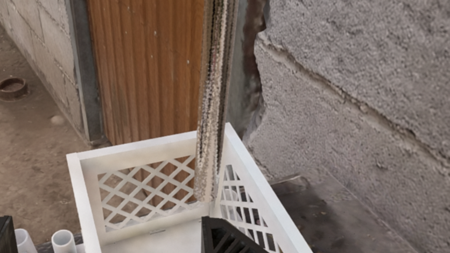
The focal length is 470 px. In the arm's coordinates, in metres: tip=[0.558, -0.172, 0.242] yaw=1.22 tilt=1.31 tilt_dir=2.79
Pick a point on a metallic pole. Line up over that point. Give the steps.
Metallic pole: at (210, 138)
Where the gripper would land: below the image
Gap right in the image ≈ 0.029 m
Gap up in the image ≈ 0.131 m
Image right, in the arm's axes = (cos(yaw), sin(yaw)) = (cos(1.22), sin(1.22)) = (0.344, 0.939)
Image up, in the arm's axes = (-sin(yaw), cos(yaw)) = (-0.939, 0.344)
Move = gap right × image right + gap up × image up = 0.029 × (0.344, 0.939) + 0.131 × (-0.939, 0.344) = (-0.113, 0.072) m
Goal = tip + move = (0.558, -0.172) + (-0.113, 0.072) = (0.445, -0.100) m
Distance to move = √((-0.113)² + 0.072²) = 0.134 m
Lined up already (within 0.02 m)? 0.134 ≥ 0.02, so no
